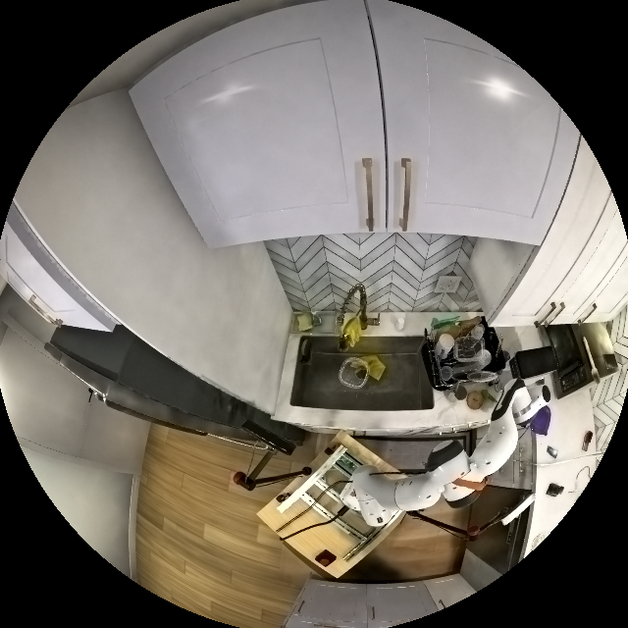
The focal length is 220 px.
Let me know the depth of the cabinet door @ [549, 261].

Approximately 36.5 centimetres

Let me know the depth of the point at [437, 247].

Approximately 80.5 centimetres

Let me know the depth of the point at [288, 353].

Approximately 119.9 centimetres

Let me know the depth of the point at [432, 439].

Approximately 149.9 centimetres

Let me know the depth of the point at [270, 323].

Approximately 99.9 centimetres

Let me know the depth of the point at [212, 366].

Approximately 57.9 centimetres

